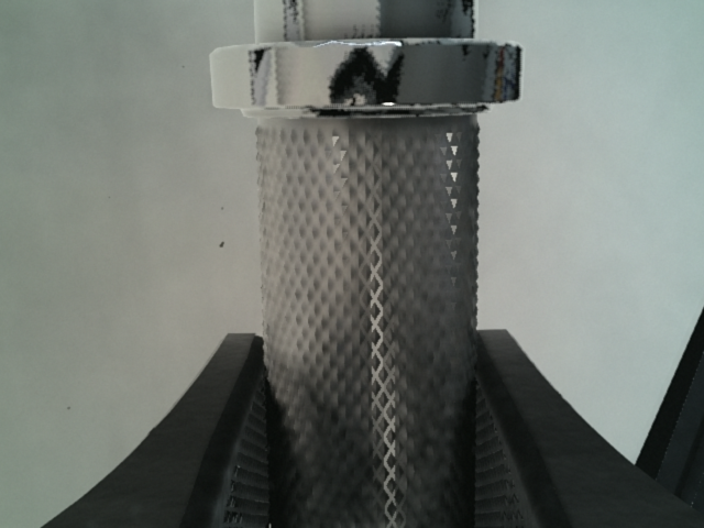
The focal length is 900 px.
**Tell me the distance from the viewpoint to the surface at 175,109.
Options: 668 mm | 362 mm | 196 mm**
196 mm

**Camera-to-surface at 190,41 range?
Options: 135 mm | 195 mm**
195 mm

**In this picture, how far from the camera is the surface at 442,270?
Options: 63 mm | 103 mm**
103 mm

